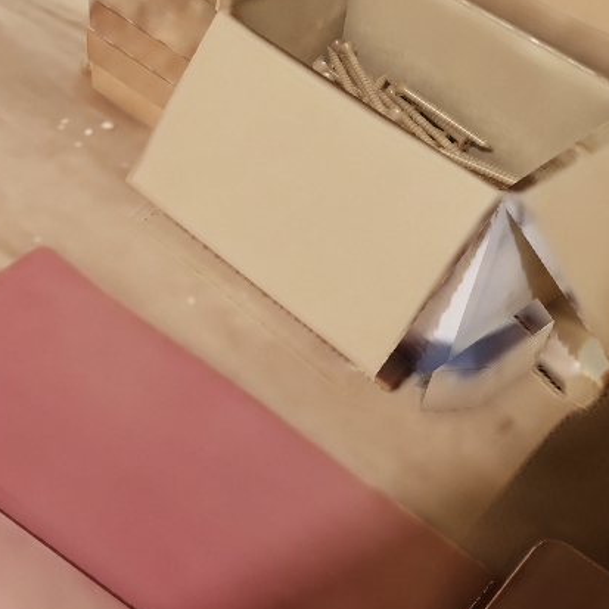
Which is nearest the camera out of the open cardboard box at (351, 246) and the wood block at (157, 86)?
The closer one is the open cardboard box.
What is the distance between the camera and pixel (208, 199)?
I'd estimate 36 centimeters.
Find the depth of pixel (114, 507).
That's 32 centimeters.
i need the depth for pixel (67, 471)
Close to 33 centimeters.
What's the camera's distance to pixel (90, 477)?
Roughly 32 centimeters.
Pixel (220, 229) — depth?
I'd estimate 36 centimeters.
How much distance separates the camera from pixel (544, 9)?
Somewhere near 37 centimeters.
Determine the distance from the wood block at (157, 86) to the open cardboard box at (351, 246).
About 16 centimeters apart.
